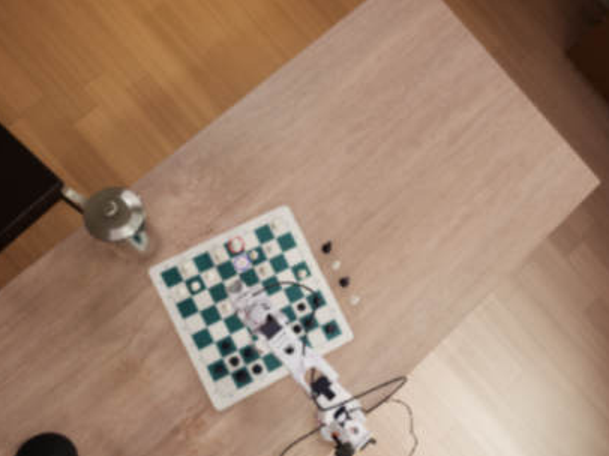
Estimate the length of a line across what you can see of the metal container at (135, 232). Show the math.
Physical size ≈ 9.6 cm
Edges: (110, 248), (153, 222)
Apparent size = sqrt((153 - 110)^2 + (248 - 222)^2) = 50 px
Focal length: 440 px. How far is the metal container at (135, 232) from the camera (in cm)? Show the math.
Depth = focal length * physical size / apparent size = 440 * 9.6 / 50 = 84.5 cm
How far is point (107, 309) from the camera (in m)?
0.956
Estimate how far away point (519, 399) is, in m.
1.870
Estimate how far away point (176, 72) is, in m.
1.809
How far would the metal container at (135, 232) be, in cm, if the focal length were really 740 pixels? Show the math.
Depth = focal length * physical size / apparent size = 740 * 9.6 / 50 = 142.1 cm
